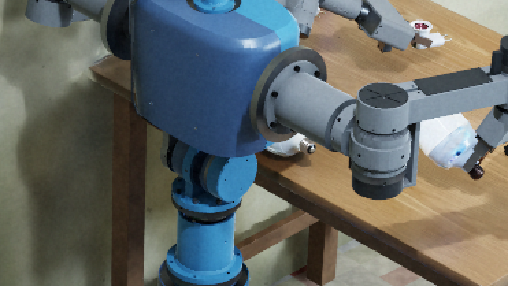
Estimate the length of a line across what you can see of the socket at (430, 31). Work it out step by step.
Real size ≈ 6.7 cm
Edge pixels: (419, 20), (443, 45)
Apparent size = √((443 - 419)² + (45 - 20)²) = 35 px
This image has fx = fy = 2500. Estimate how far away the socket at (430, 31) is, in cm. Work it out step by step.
Distance = focal length × real size / apparent size = 2500 × 6.7 / 35 = 478.6 cm
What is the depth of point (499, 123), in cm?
432.1
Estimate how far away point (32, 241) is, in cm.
487.3
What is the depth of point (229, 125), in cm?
411.9
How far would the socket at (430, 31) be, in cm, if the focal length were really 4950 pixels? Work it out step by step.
Distance = focal length × real size / apparent size = 4950 × 6.7 / 35 = 947.6 cm
